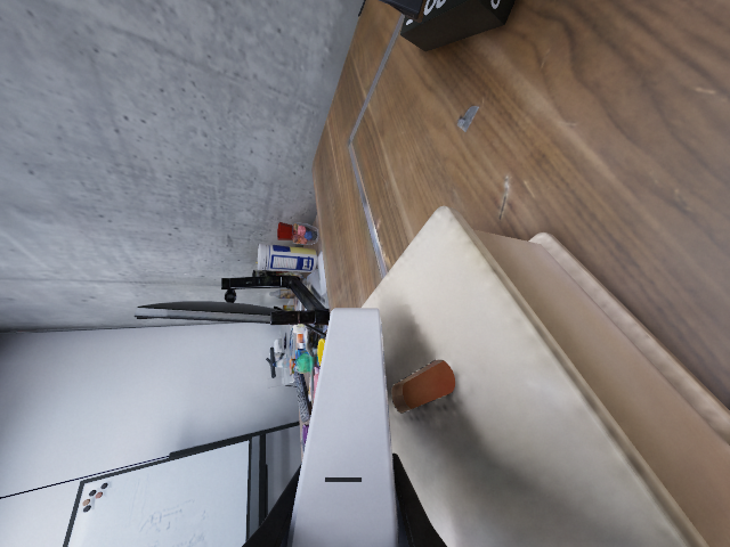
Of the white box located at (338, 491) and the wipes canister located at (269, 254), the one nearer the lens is the white box.
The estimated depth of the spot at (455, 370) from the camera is 112 mm.
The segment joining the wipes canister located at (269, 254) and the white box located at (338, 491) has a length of 926 mm.
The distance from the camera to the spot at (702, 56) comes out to 121 mm.
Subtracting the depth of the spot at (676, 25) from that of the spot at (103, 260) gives 944 mm.
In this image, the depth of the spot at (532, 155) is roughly 191 mm.
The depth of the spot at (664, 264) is 129 mm.
